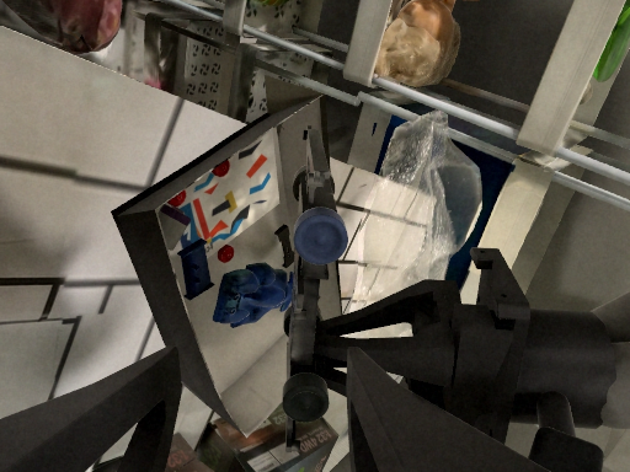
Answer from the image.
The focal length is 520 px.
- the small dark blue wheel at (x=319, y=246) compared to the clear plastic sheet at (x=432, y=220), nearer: the small dark blue wheel
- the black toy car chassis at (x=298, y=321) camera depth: 241 millimeters
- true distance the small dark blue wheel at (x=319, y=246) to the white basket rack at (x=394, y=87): 518 millimeters
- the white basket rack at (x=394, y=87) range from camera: 677 millimeters
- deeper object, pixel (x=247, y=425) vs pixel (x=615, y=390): pixel (x=247, y=425)
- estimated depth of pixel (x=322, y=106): 349 millimeters
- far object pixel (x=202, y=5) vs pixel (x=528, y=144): pixel (x=202, y=5)
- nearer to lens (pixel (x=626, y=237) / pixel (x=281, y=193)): pixel (x=281, y=193)
